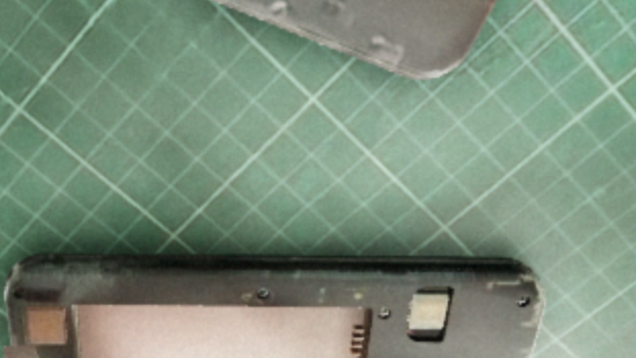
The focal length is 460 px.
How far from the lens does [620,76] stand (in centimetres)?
13.0

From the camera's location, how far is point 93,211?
10.7 cm

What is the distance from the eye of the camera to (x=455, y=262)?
133 millimetres

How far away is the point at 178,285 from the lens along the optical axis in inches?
4.37

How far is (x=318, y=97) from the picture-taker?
0.369 feet

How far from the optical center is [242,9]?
0.10 metres

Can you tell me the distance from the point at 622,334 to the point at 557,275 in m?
0.03

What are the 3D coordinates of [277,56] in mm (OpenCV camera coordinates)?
(-11, -29, 106)

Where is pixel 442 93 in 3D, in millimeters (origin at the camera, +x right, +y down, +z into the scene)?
(27, -21, 120)

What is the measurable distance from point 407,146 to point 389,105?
0.01 m

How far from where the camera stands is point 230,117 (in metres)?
0.11

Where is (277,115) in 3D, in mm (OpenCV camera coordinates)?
(-11, -16, 111)

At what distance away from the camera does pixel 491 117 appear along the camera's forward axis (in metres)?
0.13

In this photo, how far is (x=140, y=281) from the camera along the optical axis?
0.354 ft
